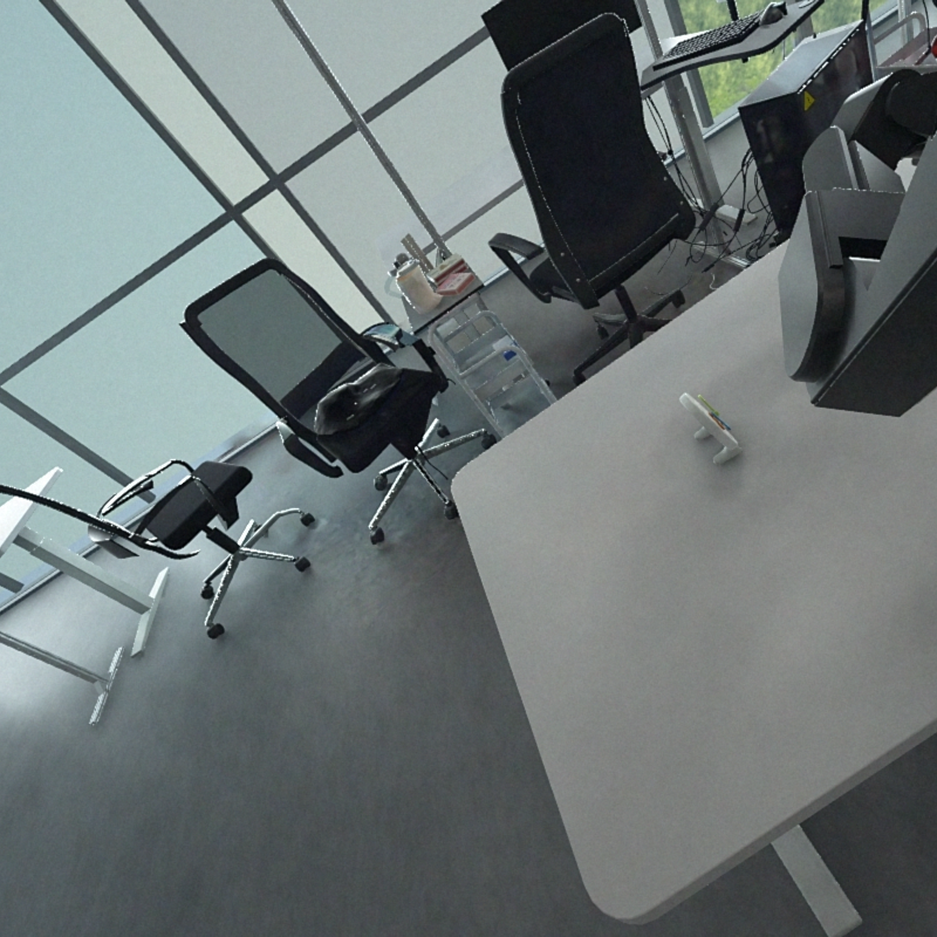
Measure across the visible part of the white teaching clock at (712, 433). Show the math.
Real size ≈ 10.1 cm
Endpoints: (682, 394), (731, 457)
Size in the image = √((731 - 682)² + (457 - 394)²) = 80 px
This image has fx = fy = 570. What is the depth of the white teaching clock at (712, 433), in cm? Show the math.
Distance = focal length · real size / size in the image = 570 · 10.1 / 80 = 72.0 cm
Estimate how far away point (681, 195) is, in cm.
186.4
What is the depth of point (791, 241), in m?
0.49
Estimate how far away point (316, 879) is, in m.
1.46
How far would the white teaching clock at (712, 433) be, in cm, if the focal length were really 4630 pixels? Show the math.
Distance = focal length · real size / size in the image = 4630 · 10.1 / 80 = 584.5 cm
